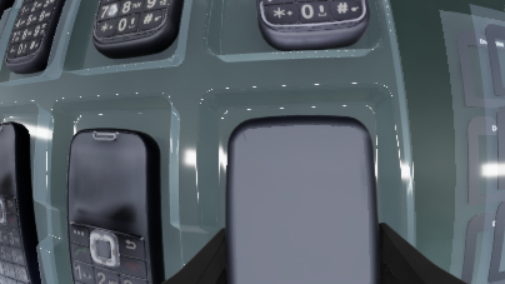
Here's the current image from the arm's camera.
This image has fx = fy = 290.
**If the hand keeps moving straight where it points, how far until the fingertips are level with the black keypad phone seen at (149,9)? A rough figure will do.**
6 centimeters

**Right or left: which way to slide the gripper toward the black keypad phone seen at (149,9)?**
Left

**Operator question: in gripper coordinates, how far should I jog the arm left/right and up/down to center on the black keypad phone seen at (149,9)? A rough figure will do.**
Left: 8 centimeters; up: 8 centimeters

